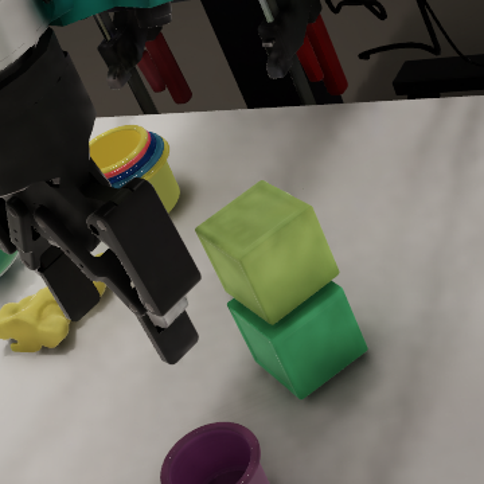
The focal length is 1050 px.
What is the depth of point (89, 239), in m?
0.486
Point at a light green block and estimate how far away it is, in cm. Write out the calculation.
Location: (272, 231)
Opposite edges: (233, 200), (305, 299)
Apparent size = sqrt((305 - 233)**2 + (299 - 200)**2) = 122 px
Actual size ~ 7.4 cm
Distance from the camera = focal length * actual size / apparent size = 1050 * 7.4 / 122 = 63.7 cm
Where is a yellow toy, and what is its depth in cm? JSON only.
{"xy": [47, 317], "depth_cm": 78.3}
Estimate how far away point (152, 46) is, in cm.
105.8
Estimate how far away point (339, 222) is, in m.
0.761
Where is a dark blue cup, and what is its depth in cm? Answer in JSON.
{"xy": [152, 147], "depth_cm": 84.5}
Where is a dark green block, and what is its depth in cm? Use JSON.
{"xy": [317, 327], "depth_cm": 62.4}
